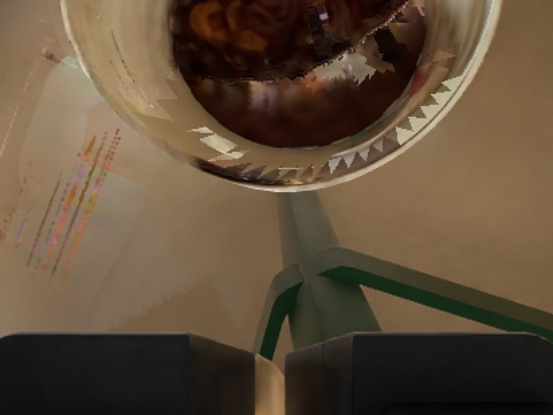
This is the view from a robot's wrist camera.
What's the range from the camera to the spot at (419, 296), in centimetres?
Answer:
about 43.9 centimetres
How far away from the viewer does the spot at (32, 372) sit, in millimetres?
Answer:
about 100 millimetres
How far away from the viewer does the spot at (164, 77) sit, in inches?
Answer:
about 22.3 inches
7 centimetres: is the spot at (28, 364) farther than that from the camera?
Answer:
yes
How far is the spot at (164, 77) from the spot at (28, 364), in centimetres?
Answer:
about 48.4 centimetres
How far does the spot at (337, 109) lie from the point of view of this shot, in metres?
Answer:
about 0.617 metres
